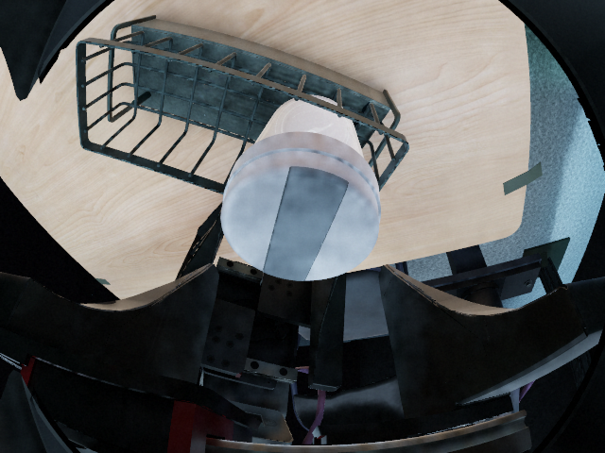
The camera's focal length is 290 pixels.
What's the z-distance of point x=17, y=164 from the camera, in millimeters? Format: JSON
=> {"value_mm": 327}
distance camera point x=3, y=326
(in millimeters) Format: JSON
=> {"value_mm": 30}
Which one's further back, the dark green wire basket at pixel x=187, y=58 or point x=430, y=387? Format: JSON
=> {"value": "dark green wire basket at pixel x=187, y=58"}
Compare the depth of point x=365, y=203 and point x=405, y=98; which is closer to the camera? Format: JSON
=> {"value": "point x=365, y=203"}
